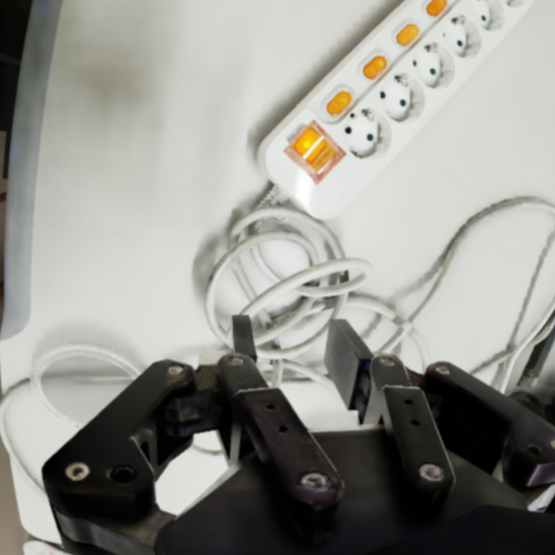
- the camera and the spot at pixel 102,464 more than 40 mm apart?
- yes
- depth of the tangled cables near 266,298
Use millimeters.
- Looks like 270 mm.
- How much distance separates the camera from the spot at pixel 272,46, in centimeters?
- Looks like 29.8 cm.
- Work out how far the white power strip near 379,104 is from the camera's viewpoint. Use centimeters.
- 29.0 cm, roughly.
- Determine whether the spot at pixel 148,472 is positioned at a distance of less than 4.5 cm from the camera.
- no
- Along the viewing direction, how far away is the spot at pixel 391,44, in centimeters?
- I'd estimate 28.0 cm.
